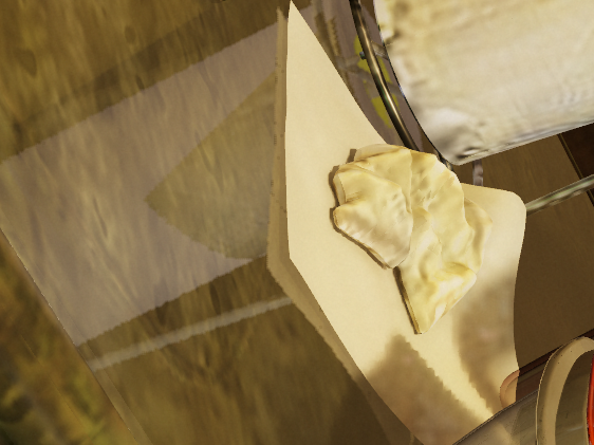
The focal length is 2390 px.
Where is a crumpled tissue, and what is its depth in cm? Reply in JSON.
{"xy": [416, 219], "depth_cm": 89.1}
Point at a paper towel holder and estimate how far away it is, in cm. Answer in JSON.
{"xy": [371, 48], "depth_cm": 95.0}
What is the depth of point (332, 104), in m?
0.90
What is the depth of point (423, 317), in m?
0.89
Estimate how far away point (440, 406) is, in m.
0.87
